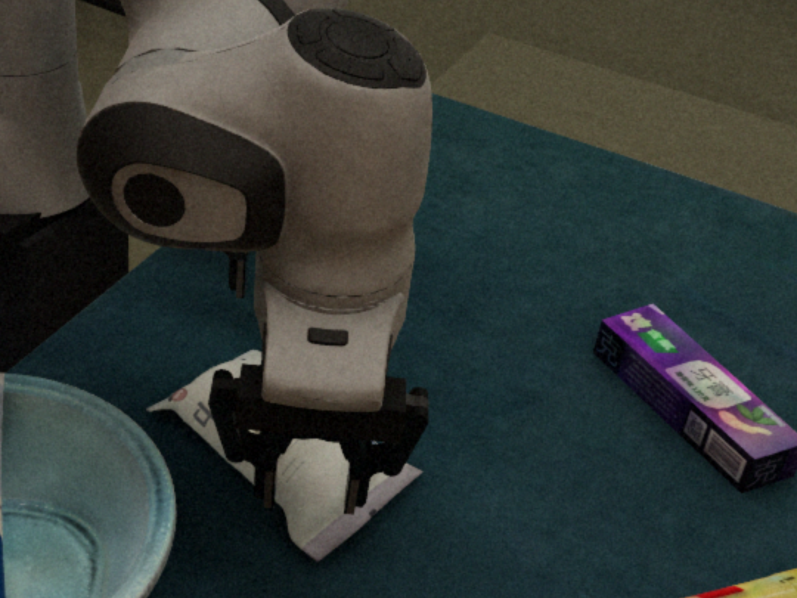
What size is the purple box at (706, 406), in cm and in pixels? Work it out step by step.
True span ≈ 19.9 cm
Edges: (607, 317), (786, 478)
Span in the image = √((786 − 607)² + (478 − 317)²) = 241 px
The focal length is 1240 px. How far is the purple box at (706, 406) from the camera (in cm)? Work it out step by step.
Distance from the camera = focal length × true span / span in the image = 1240 × 19.9 / 241 = 102.4 cm
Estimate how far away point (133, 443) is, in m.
0.83
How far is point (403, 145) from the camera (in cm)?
60.7
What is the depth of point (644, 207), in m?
1.31
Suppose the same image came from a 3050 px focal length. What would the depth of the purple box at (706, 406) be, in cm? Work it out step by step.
Distance from the camera = focal length × true span / span in the image = 3050 × 19.9 / 241 = 251.8 cm
